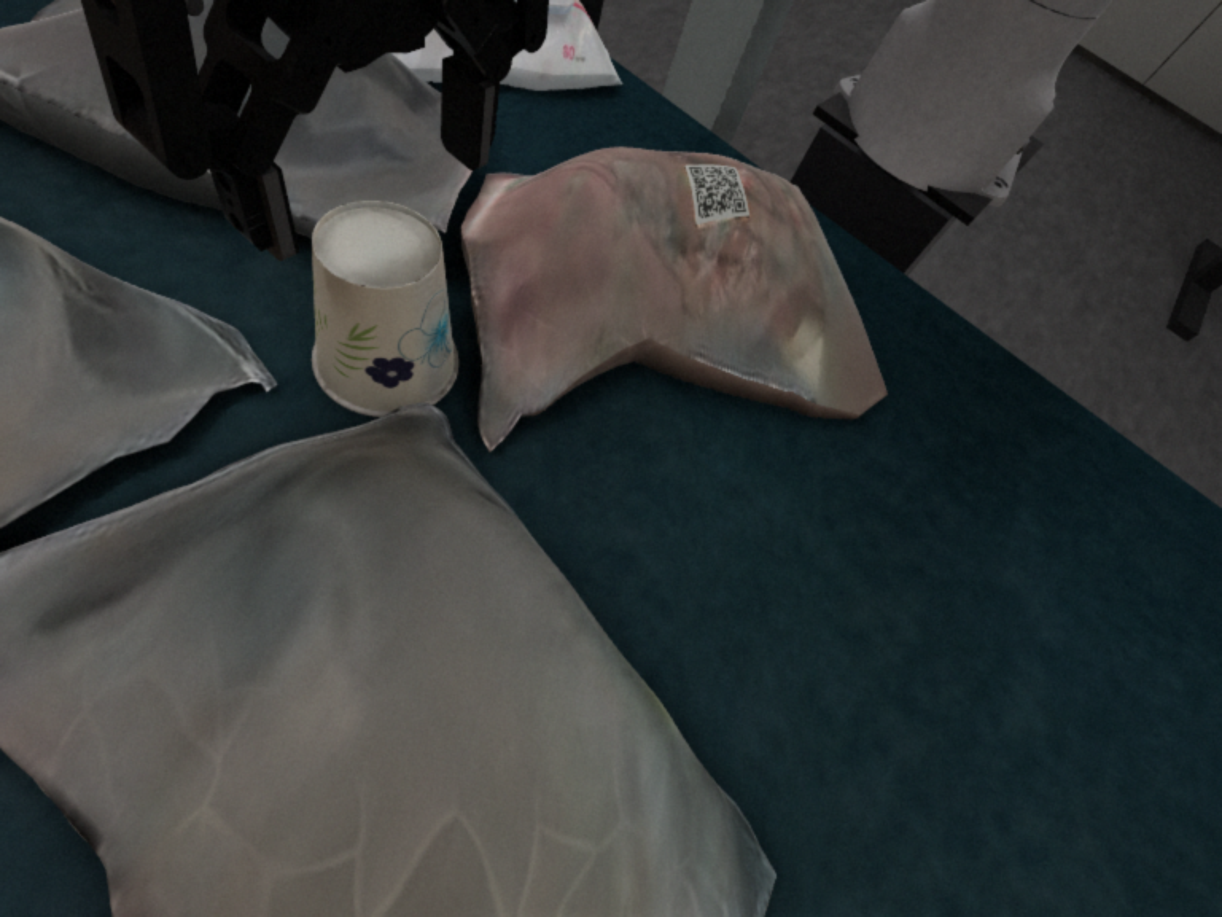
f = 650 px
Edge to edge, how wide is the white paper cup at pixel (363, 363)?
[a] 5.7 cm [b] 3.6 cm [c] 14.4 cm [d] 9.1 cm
[a]
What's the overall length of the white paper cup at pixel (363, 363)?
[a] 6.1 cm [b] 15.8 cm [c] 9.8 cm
[c]
